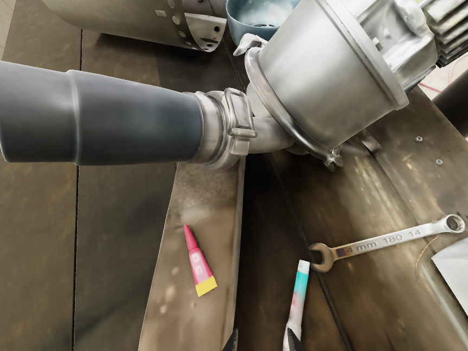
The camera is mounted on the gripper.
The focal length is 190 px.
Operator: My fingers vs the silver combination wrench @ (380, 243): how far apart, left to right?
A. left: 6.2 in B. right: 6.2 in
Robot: B. right: 6.2 in
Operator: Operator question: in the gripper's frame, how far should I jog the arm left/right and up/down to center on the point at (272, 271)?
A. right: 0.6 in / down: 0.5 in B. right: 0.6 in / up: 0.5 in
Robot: A. right: 0.6 in / down: 0.5 in
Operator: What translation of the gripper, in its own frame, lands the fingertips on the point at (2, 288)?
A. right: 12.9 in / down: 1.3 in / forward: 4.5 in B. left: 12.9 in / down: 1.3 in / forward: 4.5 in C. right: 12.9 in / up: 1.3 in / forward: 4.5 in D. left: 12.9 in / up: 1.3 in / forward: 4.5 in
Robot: B. left: 12.9 in / down: 1.3 in / forward: 4.5 in
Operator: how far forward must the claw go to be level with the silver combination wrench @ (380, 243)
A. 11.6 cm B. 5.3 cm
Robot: A. 11.6 cm
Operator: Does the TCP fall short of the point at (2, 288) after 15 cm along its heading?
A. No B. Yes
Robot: A. No
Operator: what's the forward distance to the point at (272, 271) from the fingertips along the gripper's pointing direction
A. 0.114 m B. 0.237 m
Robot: A. 0.114 m
